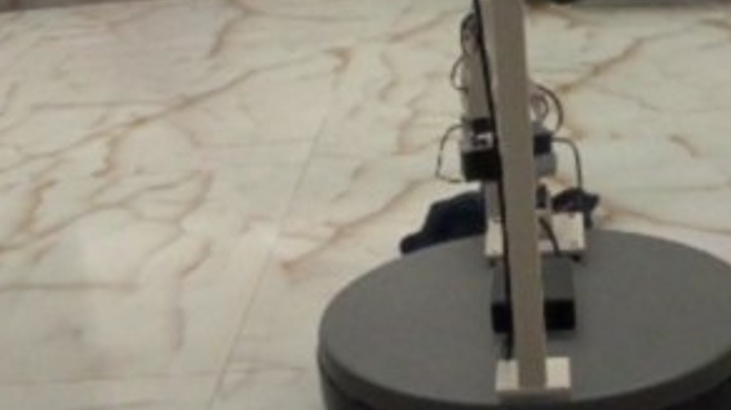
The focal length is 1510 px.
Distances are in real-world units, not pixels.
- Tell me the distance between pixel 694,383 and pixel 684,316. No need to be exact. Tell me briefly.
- approx 0.1 m
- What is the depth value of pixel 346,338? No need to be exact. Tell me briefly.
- 1.2 m.
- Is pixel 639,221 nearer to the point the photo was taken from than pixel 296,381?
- no
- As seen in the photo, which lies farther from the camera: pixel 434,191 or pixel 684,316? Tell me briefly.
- Pixel 434,191 is more distant.
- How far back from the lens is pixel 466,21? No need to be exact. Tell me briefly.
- Approximately 1.4 m.
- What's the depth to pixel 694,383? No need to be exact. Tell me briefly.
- That's 1.1 m.
